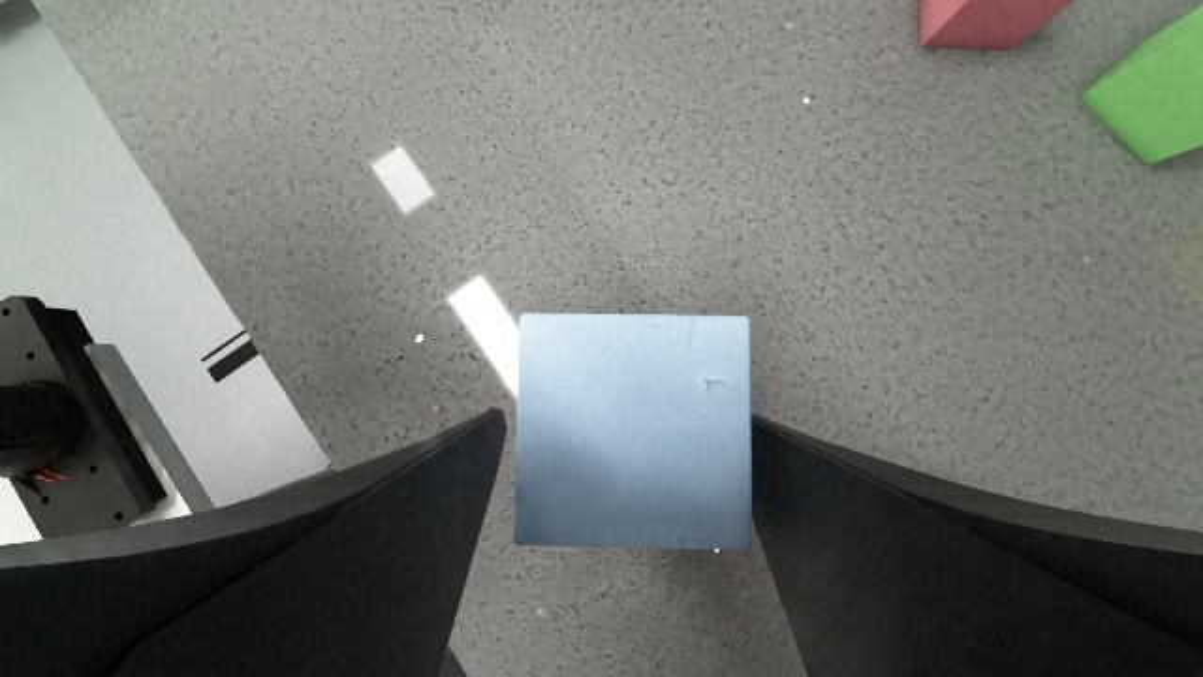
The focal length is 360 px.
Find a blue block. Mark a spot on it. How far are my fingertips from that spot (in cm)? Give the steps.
Where the fingertips would meet: pixel (615, 418), depth ~ 11.8 cm
Blue block: pixel (596, 431), depth ~ 8.5 cm
Ahead = object depth - fingertip depth = 8.5 - 11.8 = -3.3 cm
Right of the fingertips ~ -0.6 cm
Down from the fingertips ~ -0.4 cm
Total distance = sqrt(ahead**2 + right**2 + down**2) = sqrt((-3.3)**2 + (-0.6)**2 + (-0.4)**2) = 3.4 cm
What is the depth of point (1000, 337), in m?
0.197
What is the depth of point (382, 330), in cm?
19.9
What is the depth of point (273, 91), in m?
0.209
